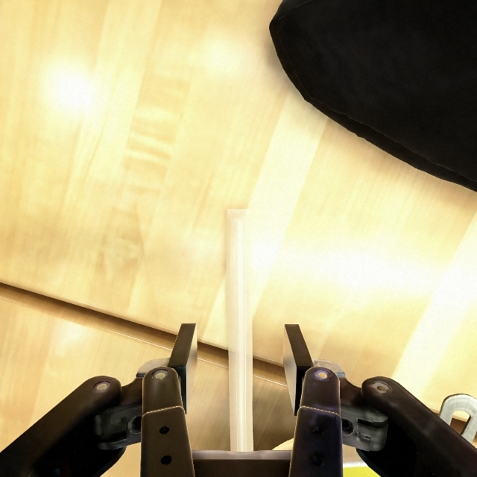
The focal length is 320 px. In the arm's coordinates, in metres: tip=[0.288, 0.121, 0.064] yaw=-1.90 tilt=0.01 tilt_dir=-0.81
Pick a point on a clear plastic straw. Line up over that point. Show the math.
Clear plastic straw: at (237, 402)
Going straight down, the gripper lands at: (239, 305)
Error right in the picture ≈ -0.001 m
Error up in the picture ≈ -0.070 m
Picture right, in the arm's axes = (cos(yaw), sin(yaw)) = (cos(-1.90), sin(-1.90)) = (-0.323, -0.946)
Picture up, in the arm's axes = (-sin(yaw), cos(yaw)) = (0.946, -0.323)
Move = error right * picture right + error up * picture up = -0.001 * (-0.323, -0.946) + (-0.070) * (0.946, -0.323) = (-0.066, 0.024) m
Goal = tip + move = (0.288, 0.121) + (-0.066, 0.024) = (0.222, 0.145) m
Distance to move = sqrt((-0.066)^2 + 0.024^2) = 0.070 m
Lined up before the move (within 0.02 m)? 0.070 >= 0.02, so no
